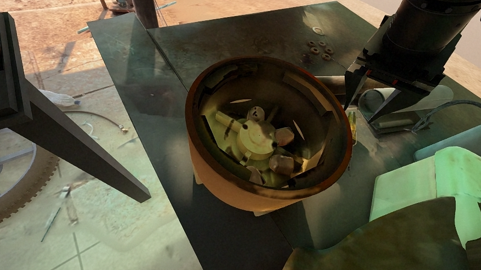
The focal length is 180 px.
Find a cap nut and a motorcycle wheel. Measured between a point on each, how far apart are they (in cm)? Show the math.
Cap nut: pixel (281, 168), depth ≈ 16.0 cm
Motorcycle wheel: pixel (29, 182), depth ≈ 81.3 cm
Difference across the image ≈ 103.9 cm
Depth difference = 81.3 - 16.0 = 65.3 cm
Distance = √(difference across the image² + depth difference²) = √(103.9² + 65.3²) = 122.7 cm
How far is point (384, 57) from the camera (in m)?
0.199
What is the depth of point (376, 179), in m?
0.261
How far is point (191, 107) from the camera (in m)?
0.126
